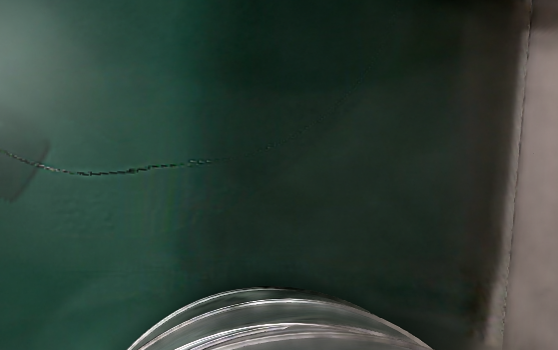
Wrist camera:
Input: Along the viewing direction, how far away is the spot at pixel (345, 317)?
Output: Roughly 328 millimeters
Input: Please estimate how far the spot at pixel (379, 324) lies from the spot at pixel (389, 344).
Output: Roughly 110 millimeters
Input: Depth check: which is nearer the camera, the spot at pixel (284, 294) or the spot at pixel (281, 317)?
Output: The spot at pixel (281, 317)
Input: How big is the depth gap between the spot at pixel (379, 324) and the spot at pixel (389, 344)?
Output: Roughly 108 millimeters
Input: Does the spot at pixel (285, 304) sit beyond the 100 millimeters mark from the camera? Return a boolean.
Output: True
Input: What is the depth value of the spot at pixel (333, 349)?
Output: Roughly 214 millimeters
